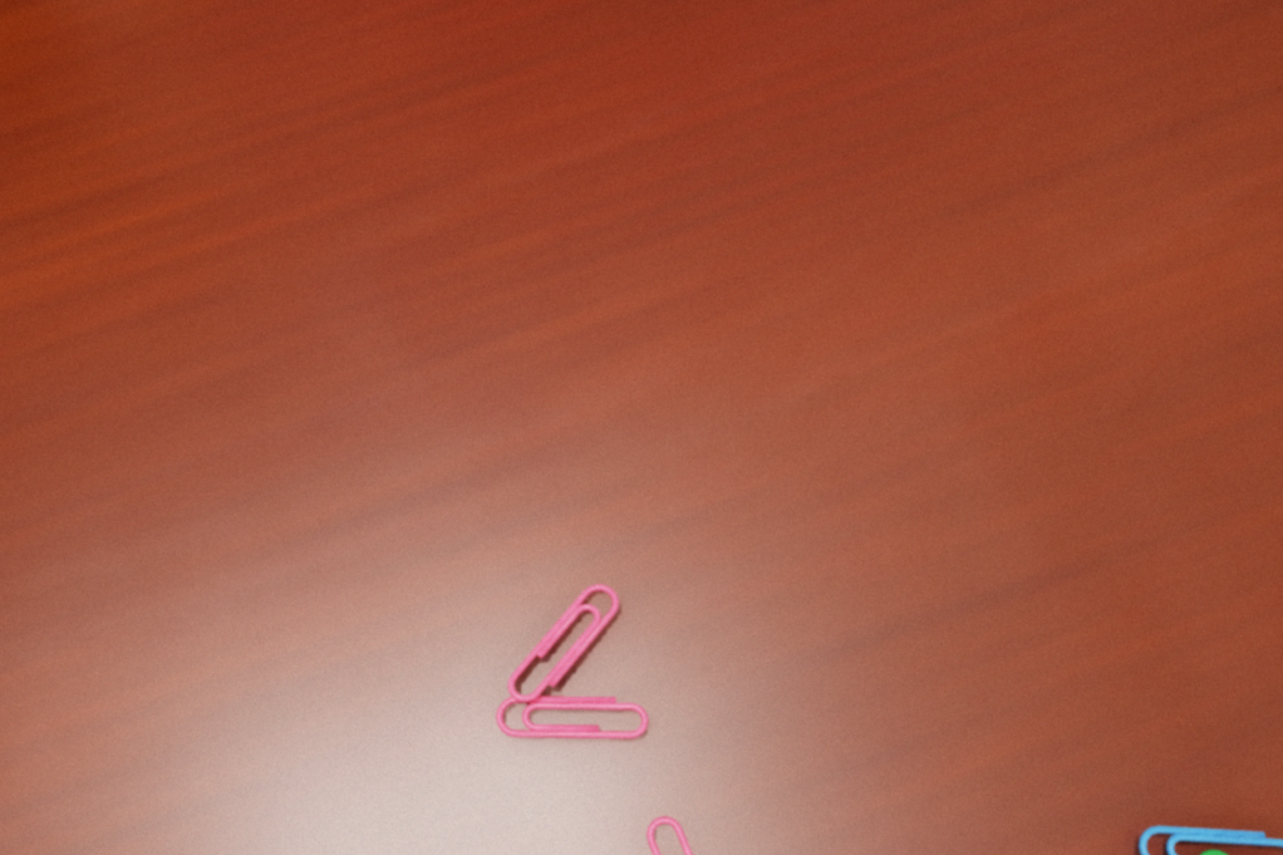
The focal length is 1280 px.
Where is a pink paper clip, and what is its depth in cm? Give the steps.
Pixel: (560, 624)
Edges: (516, 700), (611, 588)
Size in the image = √((611 − 516)² + (700 − 588)²) = 147 px
Real size ≈ 2.8 cm
Distance from the camera = focal length × real size / size in the image = 1280 × 2.8 / 147 = 24.4 cm
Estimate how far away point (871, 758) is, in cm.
23.4
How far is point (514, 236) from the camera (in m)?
0.27
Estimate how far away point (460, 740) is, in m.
0.24
